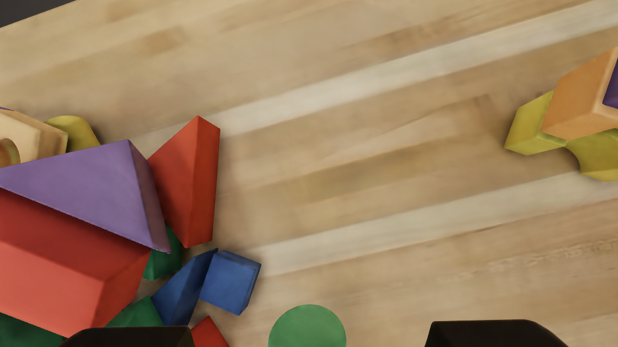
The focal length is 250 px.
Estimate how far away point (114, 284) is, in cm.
12.7
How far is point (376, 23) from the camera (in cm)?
22.6
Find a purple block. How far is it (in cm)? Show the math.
Location: (99, 174)
Edges: (82, 220), (113, 142)
Size in pixels = sqrt((113 - 82)^2 + (220 - 142)^2) = 84 px
Physical size ≈ 5.1 cm
Depth = focal length * physical size / size in pixels = 250 * 5.1 / 84 = 15.2 cm
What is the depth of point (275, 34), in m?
0.238
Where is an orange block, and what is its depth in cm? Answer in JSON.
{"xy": [571, 95], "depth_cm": 14.5}
